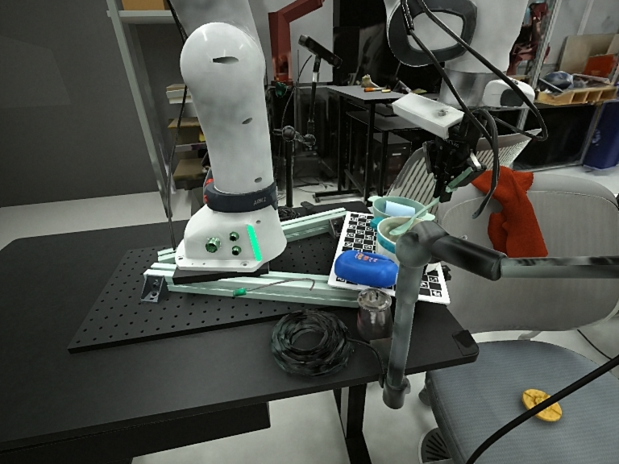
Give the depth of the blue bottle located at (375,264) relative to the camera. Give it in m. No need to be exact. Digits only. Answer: 0.53
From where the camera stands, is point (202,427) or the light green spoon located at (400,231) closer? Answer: point (202,427)
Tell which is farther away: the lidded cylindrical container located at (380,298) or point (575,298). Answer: point (575,298)
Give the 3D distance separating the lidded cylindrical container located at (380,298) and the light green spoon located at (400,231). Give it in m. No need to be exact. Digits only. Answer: 0.18
